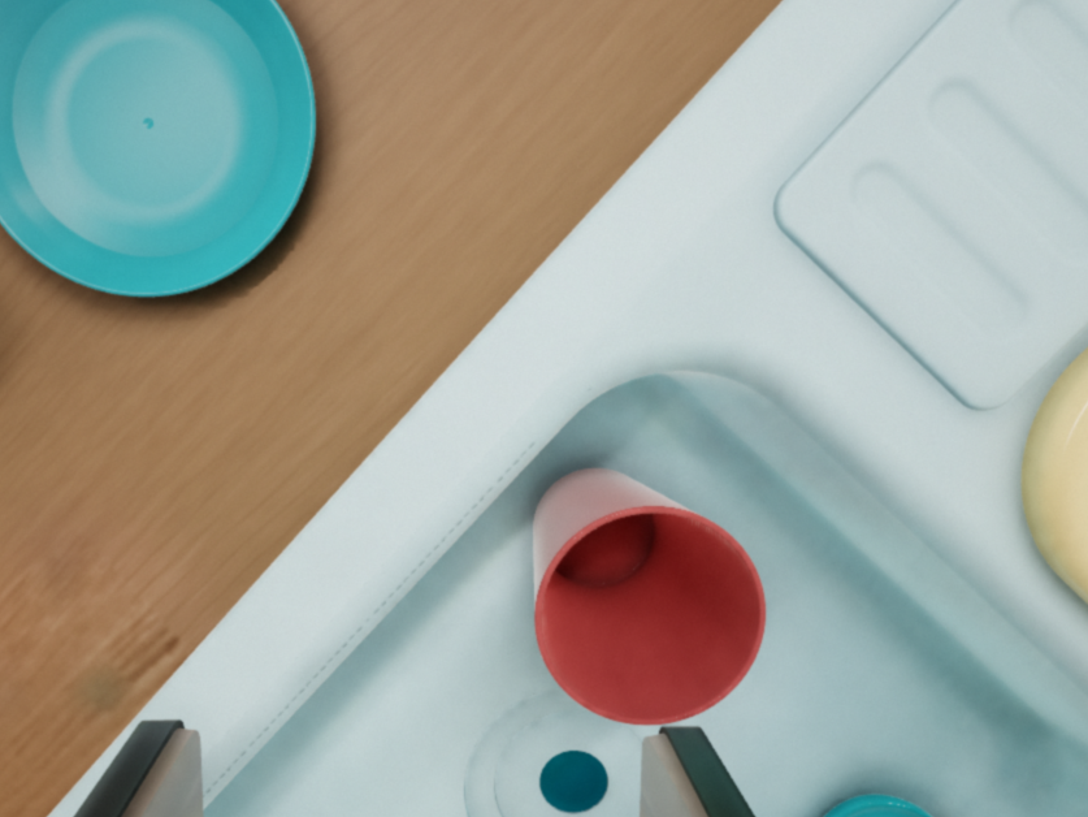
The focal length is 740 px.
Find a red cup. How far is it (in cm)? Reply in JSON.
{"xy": [644, 558], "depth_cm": 18.5}
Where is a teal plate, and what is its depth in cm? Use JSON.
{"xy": [167, 115], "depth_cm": 21.2}
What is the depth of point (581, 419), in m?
0.18
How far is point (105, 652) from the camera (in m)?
0.24
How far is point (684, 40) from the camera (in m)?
0.21
